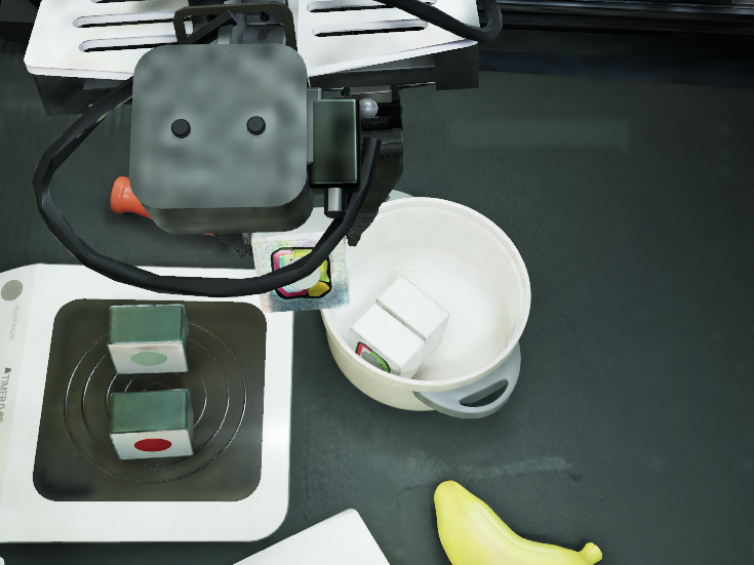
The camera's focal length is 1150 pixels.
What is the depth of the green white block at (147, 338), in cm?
62.5
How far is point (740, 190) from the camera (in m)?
0.758
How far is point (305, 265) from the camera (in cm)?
31.2
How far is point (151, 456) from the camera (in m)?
0.590
